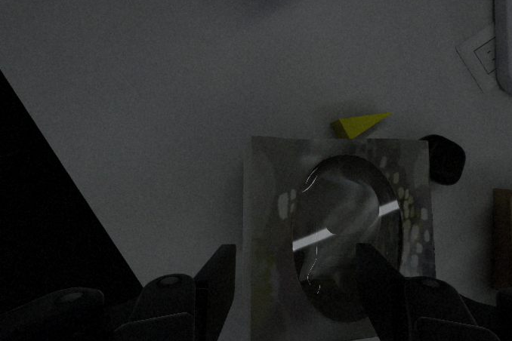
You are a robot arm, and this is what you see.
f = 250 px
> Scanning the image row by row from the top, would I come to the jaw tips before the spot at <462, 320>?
yes
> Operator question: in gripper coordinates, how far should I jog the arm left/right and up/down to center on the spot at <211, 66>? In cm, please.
9 to the left, 15 up
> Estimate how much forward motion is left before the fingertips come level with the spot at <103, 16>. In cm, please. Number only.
13
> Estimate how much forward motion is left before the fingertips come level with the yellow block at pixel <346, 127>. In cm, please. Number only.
15
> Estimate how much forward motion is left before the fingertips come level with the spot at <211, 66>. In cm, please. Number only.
15
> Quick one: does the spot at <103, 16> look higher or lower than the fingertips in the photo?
higher
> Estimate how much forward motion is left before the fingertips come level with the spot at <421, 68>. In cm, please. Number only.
20
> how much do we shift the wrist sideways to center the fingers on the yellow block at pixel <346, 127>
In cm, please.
6 to the right
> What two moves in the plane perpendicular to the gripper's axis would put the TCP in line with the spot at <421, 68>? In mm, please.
168 to the right, 168 up
